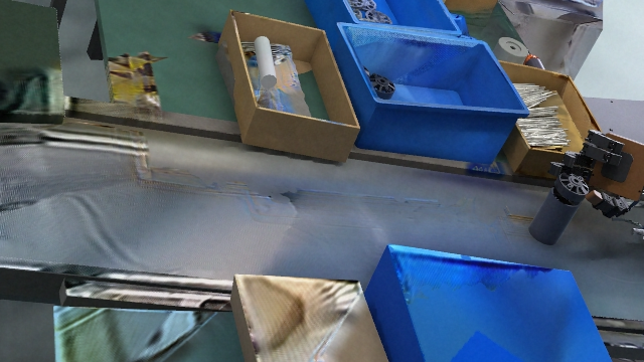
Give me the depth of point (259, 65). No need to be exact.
302 cm.
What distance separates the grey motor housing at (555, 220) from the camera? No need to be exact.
301 cm.
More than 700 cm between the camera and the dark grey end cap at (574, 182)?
No.
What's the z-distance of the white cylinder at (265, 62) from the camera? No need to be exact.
301 cm.
